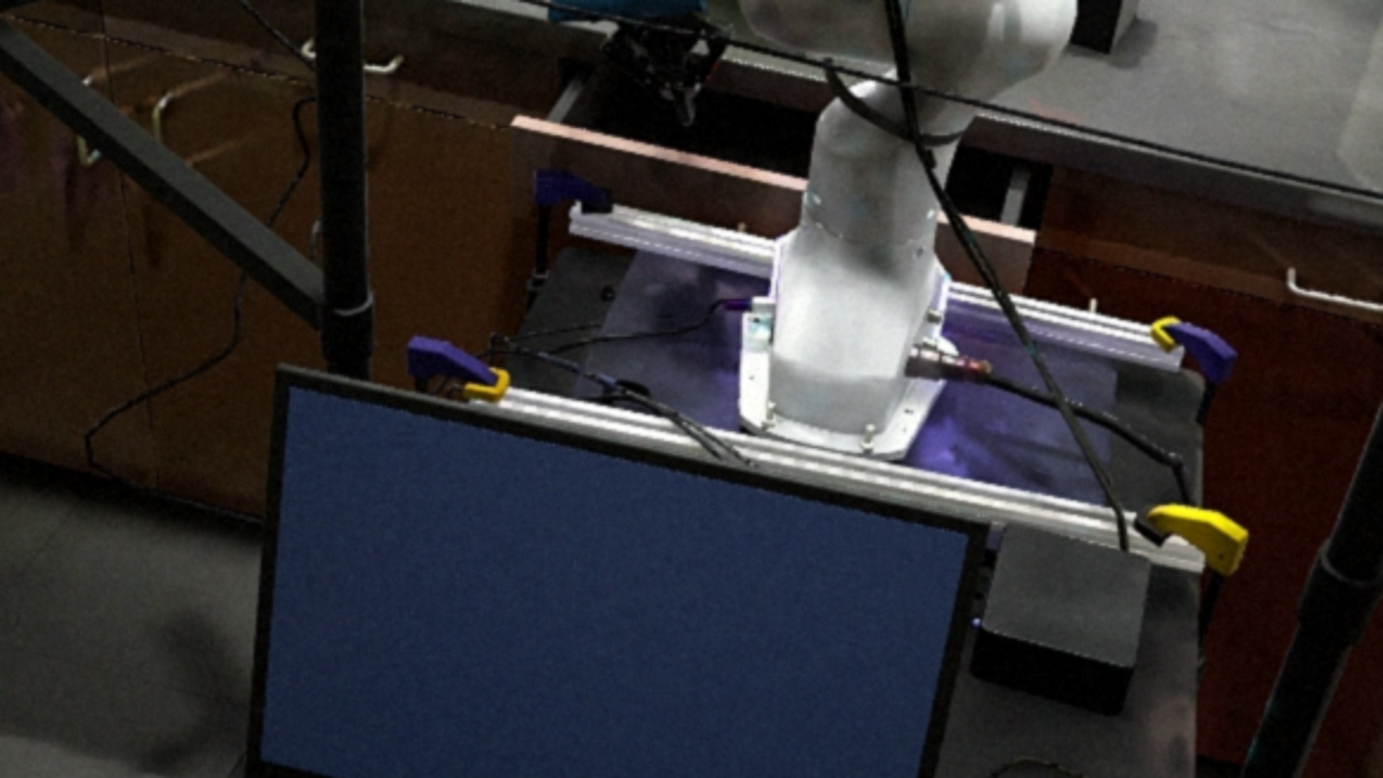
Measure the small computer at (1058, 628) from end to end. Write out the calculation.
Physical span ≈ 12.4 cm
Endpoints: (1039, 697), (1083, 541)
Apparent span = √((1083 - 1039)² + (697 - 541)²) = 162 px
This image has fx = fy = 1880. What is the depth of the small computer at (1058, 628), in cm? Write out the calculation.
Distance from the camera = focal length · physical span / apparent span = 1880 · 12.4 / 162 = 143.9 cm
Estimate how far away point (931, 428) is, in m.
1.55
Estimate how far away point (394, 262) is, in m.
2.12
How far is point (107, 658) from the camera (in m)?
2.30
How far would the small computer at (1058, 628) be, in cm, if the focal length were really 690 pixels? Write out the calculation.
Distance from the camera = focal length · physical span / apparent span = 690 · 12.4 / 162 = 52.8 cm
